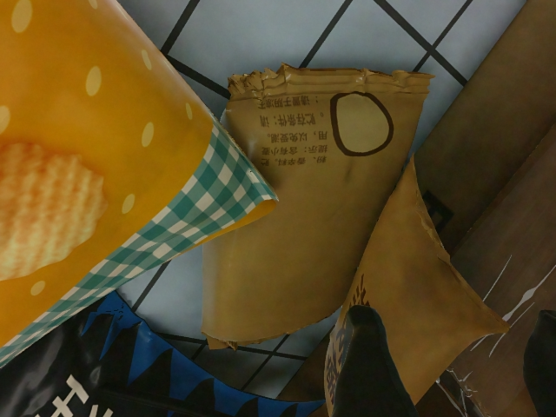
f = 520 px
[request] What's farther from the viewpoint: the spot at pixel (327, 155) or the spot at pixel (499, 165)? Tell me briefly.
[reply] Farther: the spot at pixel (499, 165)
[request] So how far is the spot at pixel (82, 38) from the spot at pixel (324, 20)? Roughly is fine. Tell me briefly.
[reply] My estimate is 3 inches.
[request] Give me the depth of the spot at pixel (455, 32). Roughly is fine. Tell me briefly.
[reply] Looks like 7 inches.
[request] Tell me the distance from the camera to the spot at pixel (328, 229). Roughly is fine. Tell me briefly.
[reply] It's about 6 inches away.
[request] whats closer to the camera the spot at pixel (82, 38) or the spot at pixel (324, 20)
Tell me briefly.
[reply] I'd say the spot at pixel (82, 38).
